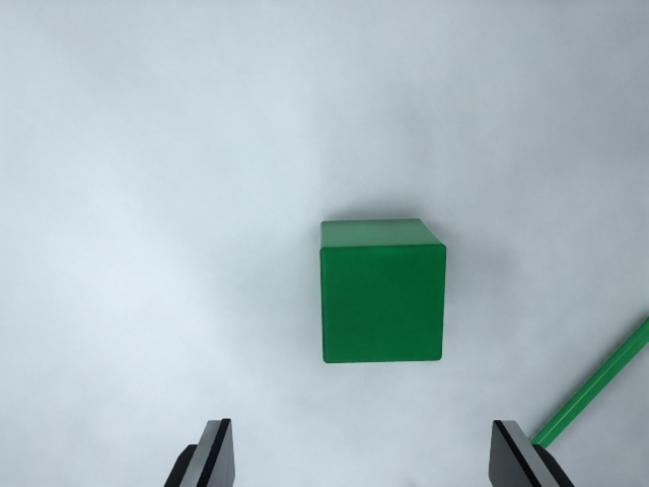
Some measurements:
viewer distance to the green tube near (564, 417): 25.0 cm
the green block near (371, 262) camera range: 18.1 cm
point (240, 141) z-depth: 21.8 cm
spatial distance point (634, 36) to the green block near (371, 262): 15.6 cm
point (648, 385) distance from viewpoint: 25.3 cm
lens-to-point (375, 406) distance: 25.6 cm
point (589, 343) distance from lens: 24.6 cm
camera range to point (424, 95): 21.3 cm
